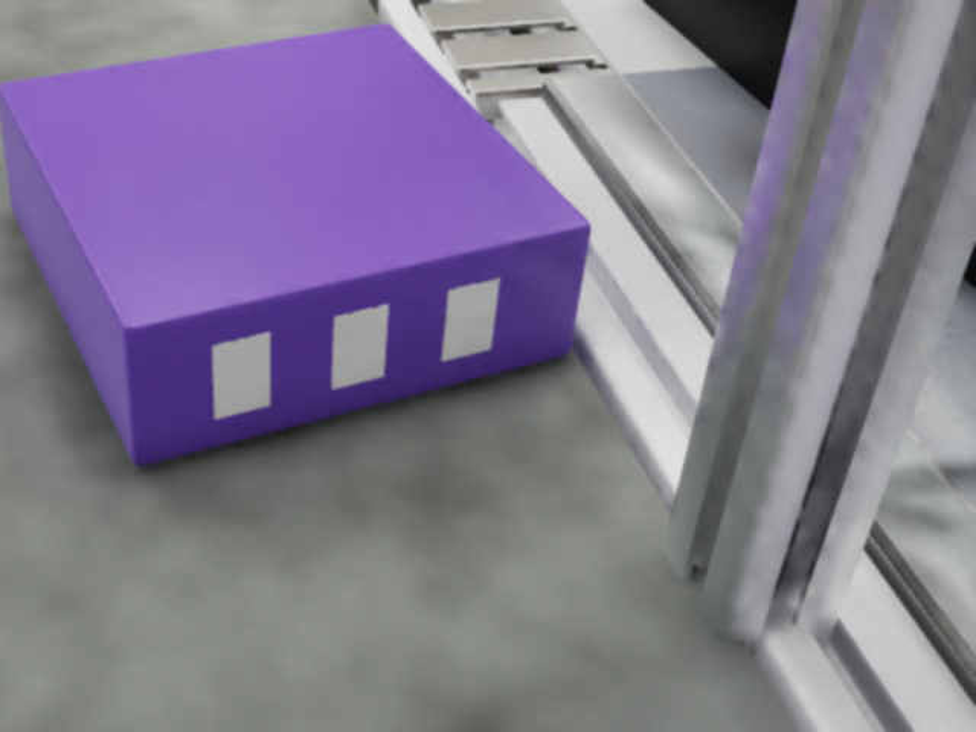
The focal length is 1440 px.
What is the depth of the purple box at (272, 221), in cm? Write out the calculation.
Physical size ≈ 12.8 cm
Endpoints: (46, 281), (522, 156)
Size in pixels = √((522 − 46)² + (281 − 156)²) = 492 px
Distance from the camera = focal length × physical size / size in pixels = 1440 × 12.8 / 492 = 37.5 cm
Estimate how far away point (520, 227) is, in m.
0.351
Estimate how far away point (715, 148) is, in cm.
46.0
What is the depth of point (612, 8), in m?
0.538
